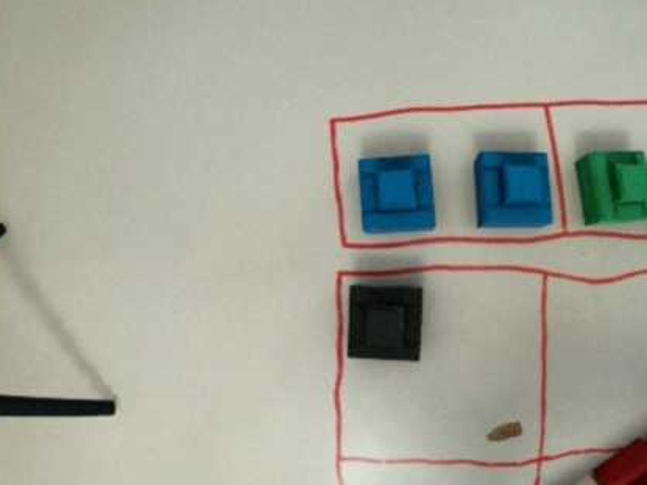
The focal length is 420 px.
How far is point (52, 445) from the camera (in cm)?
25.5
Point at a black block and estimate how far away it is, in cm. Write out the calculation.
Pixel: (382, 332)
Endpoints: (383, 360), (386, 285)
Size in the image = sqrt((386 - 383)^2 + (360 - 285)^2) = 75 px
Physical size ≈ 3.2 cm
Distance from the camera = focal length * physical size / size in the image = 420 * 3.2 / 75 = 17.9 cm
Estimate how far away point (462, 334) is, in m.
0.190
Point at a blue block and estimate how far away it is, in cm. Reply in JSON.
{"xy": [513, 178], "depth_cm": 15.4}
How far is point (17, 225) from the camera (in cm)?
25.7
